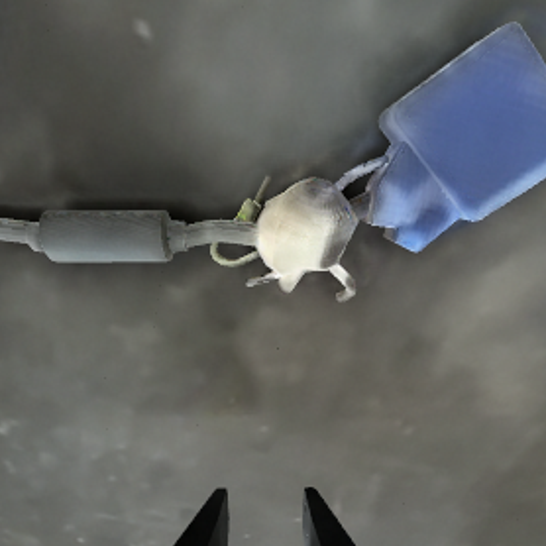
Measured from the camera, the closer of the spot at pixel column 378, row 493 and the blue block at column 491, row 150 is the blue block at column 491, row 150.
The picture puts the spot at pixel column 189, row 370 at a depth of 4.7 inches.
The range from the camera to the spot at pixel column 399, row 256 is 4.4 inches.
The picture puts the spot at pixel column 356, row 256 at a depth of 4.4 inches.
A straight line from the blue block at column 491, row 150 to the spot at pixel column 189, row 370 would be 4.0 inches long.
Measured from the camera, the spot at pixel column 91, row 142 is 4.1 inches away.
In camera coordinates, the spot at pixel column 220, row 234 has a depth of 3.8 inches.
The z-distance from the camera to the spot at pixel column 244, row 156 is 4.1 inches.
